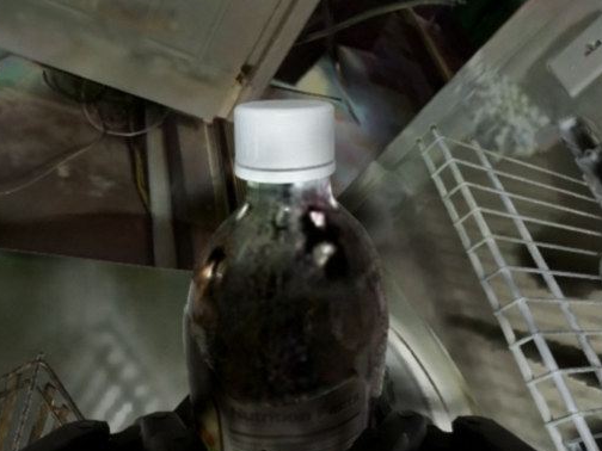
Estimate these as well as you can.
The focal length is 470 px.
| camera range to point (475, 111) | 77.6 cm. |
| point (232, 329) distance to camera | 13.2 cm. |
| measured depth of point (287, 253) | 13.2 cm. |
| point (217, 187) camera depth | 168.5 cm. |
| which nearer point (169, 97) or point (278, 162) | Point (278, 162). |
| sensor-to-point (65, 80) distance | 182.3 cm. |
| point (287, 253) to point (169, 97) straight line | 172.6 cm. |
